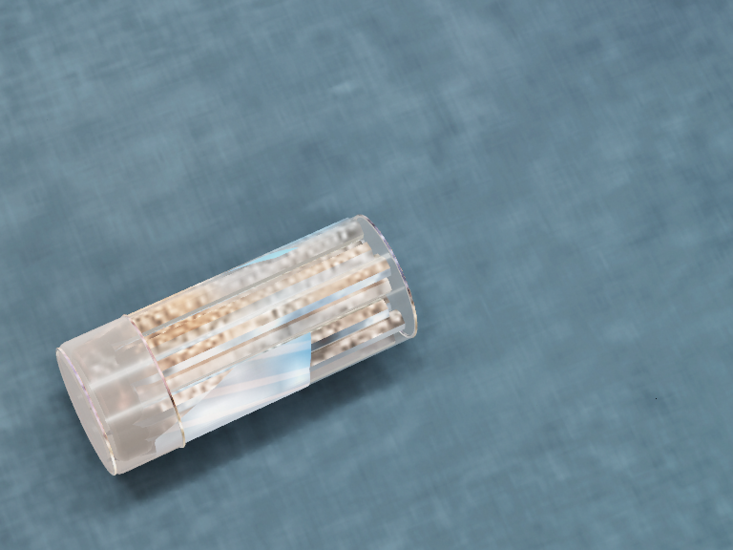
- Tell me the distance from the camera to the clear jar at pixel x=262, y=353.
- 782 millimeters.
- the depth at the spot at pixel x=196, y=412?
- 780 millimeters.
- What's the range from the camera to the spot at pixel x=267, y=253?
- 810 millimeters.
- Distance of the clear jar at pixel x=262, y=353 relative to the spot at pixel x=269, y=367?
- 6 millimeters.
